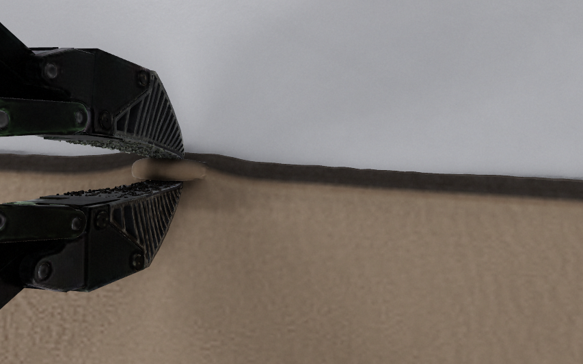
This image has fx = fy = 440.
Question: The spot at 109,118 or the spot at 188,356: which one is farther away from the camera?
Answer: Probably the spot at 188,356.

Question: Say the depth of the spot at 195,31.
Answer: About 21.8cm from the camera.

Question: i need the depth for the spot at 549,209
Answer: Approximately 17.7cm.

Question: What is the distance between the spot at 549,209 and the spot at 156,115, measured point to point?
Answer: About 16.4cm apart.

